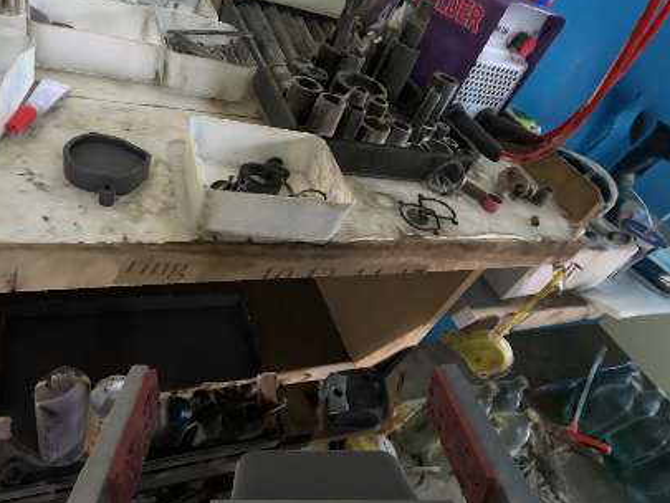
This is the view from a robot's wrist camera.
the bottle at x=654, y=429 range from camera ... 143.9 cm
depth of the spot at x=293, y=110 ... 40.6 cm
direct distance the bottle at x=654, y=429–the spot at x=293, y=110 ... 154.3 cm
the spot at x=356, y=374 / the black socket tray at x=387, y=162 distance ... 39.8 cm
